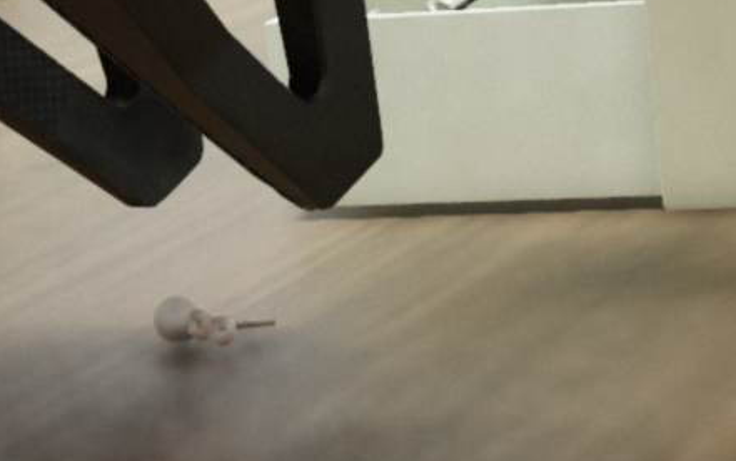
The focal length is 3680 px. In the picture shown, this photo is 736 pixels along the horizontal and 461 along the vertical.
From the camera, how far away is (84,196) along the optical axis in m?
0.64

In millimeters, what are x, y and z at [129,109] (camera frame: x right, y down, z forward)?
(-33, -17, 514)

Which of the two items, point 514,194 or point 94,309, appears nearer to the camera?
point 94,309

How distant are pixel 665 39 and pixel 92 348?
0.349 feet

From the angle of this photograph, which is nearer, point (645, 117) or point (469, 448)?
point (469, 448)

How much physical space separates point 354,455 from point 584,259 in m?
0.10

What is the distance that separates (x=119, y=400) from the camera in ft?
1.61

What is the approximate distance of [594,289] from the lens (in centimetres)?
52.4

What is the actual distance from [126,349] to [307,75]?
0.179 ft

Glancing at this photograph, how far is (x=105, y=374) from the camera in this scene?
19.88 inches

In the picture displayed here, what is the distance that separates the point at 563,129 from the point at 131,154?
0.09m

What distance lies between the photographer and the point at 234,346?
1.685 ft

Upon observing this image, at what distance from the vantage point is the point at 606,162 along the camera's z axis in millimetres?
577

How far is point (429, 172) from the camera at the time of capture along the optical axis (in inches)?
23.14

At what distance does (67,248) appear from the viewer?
59.6cm

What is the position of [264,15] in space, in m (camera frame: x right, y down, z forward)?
(-0.024, -0.049, 0.838)

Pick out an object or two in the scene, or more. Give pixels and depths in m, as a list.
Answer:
- pearl stud (174, 311): 0.514 m

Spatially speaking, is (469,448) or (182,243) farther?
(182,243)
